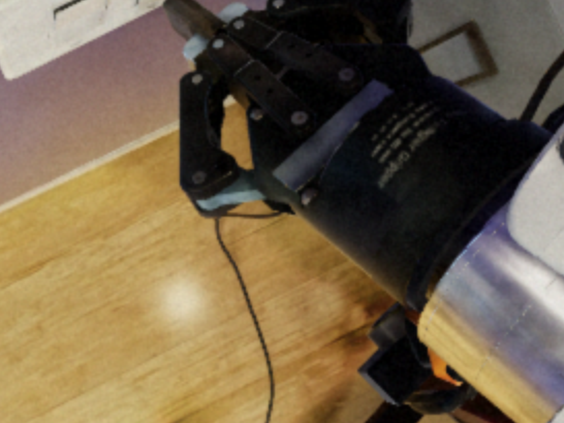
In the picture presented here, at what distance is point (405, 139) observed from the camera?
10.10 inches

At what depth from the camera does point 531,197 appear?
0.228m

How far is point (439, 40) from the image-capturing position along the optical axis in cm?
106.6

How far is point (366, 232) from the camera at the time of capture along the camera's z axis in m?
0.265

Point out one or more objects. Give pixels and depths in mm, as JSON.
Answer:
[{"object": "white light switch", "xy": [15, 3], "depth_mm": 265}]

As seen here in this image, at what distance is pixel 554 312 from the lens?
0.739ft

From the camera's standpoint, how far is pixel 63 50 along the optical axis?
0.374 metres

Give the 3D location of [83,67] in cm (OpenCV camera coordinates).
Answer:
(-13.2, -9.7, 48.1)

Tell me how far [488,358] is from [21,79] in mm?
307

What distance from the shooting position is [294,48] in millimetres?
306

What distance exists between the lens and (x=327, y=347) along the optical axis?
5.175 ft

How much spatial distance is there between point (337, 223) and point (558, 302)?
0.076 m

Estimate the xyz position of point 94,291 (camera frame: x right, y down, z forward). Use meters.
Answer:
(-0.376, 0.161, 1.450)
